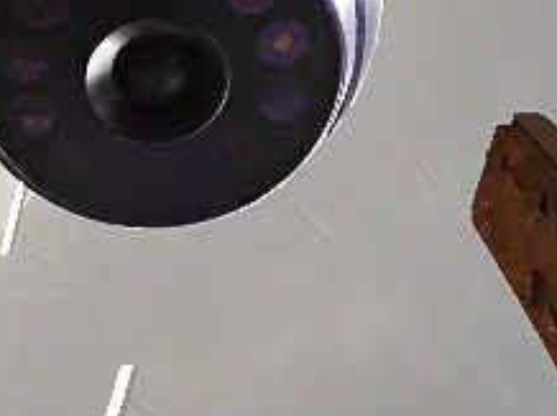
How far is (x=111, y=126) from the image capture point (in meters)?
0.115

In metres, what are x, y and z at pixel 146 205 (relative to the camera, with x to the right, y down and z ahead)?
(-0.026, 0.000, 0.129)

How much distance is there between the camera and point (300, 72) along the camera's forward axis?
0.380ft

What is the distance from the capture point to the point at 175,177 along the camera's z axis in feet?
0.413

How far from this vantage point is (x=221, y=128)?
0.120m

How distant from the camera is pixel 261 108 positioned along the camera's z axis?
119mm

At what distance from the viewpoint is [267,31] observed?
10.9 cm

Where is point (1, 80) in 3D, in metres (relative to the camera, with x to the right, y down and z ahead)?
(-0.048, -0.022, 0.106)

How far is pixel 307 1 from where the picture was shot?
10.7 centimetres

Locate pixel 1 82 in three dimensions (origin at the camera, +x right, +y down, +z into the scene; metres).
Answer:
(-0.048, -0.021, 0.107)

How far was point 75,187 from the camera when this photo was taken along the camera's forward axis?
124 millimetres

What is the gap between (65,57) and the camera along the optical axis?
10.6 cm
